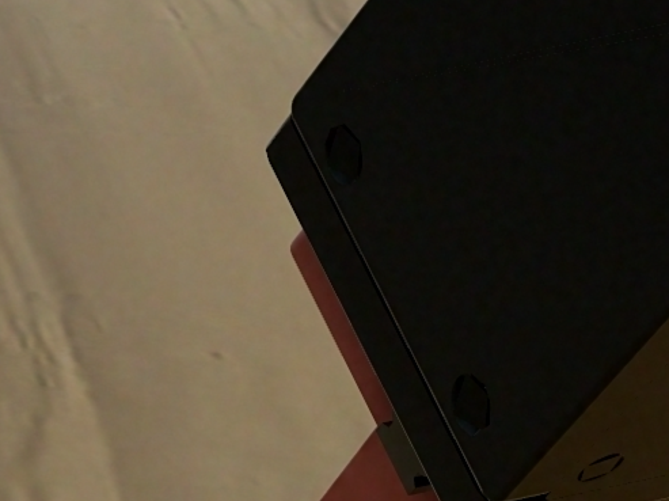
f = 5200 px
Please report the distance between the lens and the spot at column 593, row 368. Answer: 44.2 cm
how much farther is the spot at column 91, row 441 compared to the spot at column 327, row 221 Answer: 21.0 cm
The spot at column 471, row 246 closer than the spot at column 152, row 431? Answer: yep
